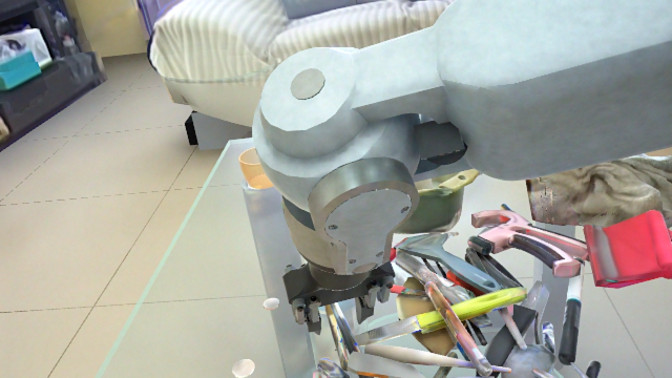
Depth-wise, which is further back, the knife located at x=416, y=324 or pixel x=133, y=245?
pixel x=133, y=245
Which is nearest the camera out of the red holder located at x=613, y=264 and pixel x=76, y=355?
the red holder located at x=613, y=264
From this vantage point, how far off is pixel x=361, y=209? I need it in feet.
1.0 ft
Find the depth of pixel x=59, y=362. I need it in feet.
4.0 ft
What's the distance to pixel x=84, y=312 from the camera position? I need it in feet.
4.5 ft
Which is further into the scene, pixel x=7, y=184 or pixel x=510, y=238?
pixel x=7, y=184
